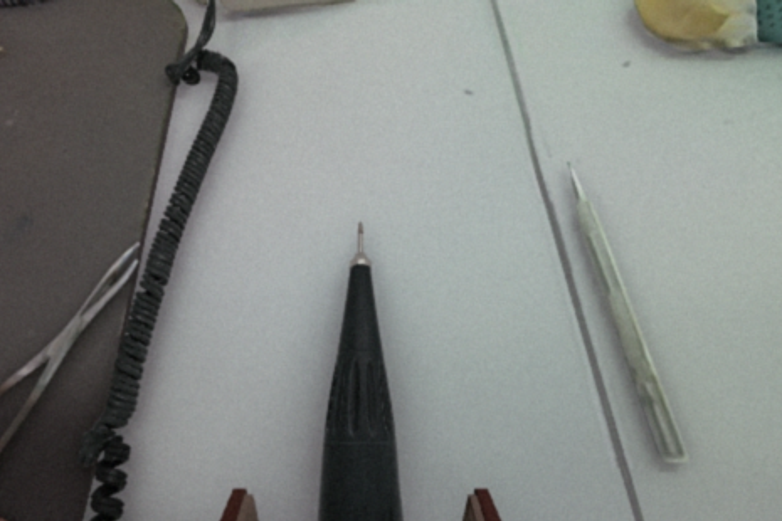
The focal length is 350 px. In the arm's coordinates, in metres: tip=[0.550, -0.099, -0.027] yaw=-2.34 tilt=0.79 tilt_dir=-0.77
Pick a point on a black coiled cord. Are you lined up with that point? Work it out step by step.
Black coiled cord: pixel (177, 210)
Where the gripper would land if it went straight down: (360, 512)
Offset right in the image ≈ -0.085 m
Offset up in the image ≈ 0.119 m
Image right, in the arm's axes = (cos(yaw), sin(yaw)) = (cos(-2.34), sin(-2.34)) = (-0.696, -0.718)
Image up, in the arm's axes = (-sin(yaw), cos(yaw)) = (0.718, -0.696)
Move = offset right × image right + offset up × image up = -0.085 × (-0.696, -0.718) + 0.119 × (0.718, -0.696) = (0.145, -0.022) m
Target = tip + move = (0.550, -0.099) + (0.145, -0.022) = (0.695, -0.121) m
Distance to move = √(0.145² + (-0.022)²) = 0.147 m
Lined up (within 0.02 m)? 0.147 ≥ 0.02, so no
